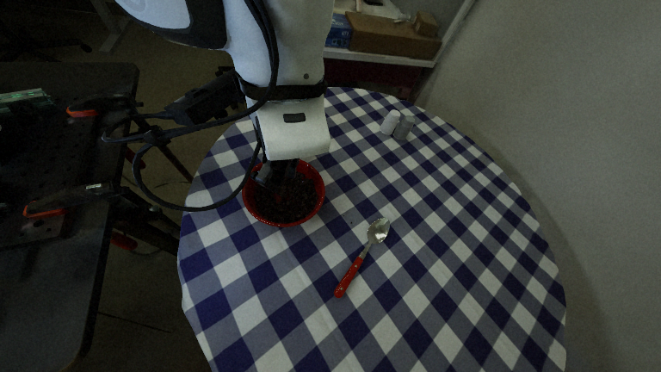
The depth of the white shaker at (385,129) is 619mm.
As the crow flies, the white shaker at (385,129) to the red bowl at (306,169) is 316mm.
Of the red bowl at (306,169) and the small carton at (424,28), the one with the larger depth is the small carton.
